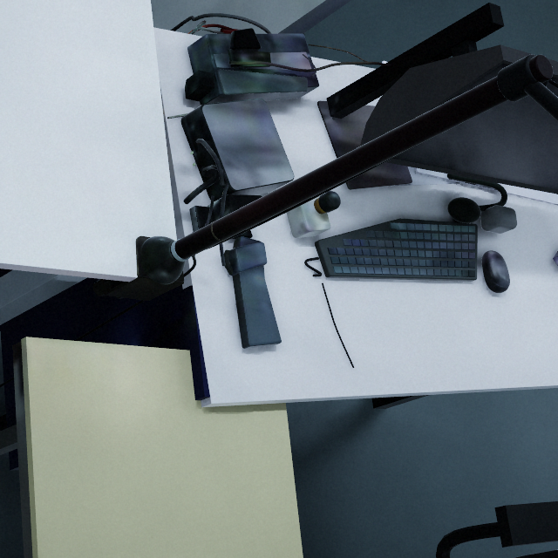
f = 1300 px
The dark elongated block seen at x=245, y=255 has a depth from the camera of 1.98 m.
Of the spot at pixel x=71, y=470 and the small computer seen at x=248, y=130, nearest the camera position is the spot at pixel x=71, y=470.
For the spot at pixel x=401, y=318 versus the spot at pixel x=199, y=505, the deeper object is the spot at pixel x=401, y=318.
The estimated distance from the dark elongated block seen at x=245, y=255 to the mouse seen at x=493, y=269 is 0.59 m.
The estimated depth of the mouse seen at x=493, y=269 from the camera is 2.37 m.
